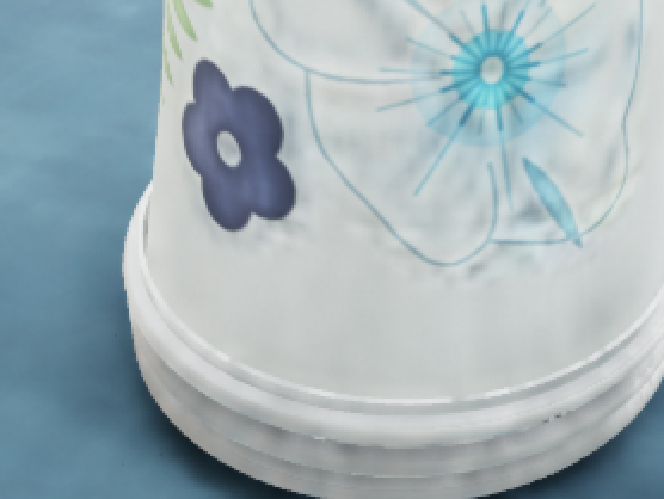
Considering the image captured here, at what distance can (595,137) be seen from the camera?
0.14 meters

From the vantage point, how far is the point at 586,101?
0.14m

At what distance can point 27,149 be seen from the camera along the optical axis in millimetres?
217

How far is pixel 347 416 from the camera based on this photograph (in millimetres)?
156

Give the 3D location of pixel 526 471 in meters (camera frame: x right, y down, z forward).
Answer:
(0.023, 0.026, 0.164)

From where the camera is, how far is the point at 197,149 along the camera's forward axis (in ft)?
0.50

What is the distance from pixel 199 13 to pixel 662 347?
71 mm

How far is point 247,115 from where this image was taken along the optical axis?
0.471 ft

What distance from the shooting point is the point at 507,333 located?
0.15 metres

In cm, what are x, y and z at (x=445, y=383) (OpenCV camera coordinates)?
(1.2, 1.5, 15.5)

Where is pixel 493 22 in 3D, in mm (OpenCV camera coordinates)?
(15, -21, 130)

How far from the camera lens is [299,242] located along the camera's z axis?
0.15 metres

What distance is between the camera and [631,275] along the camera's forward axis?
6.29 inches
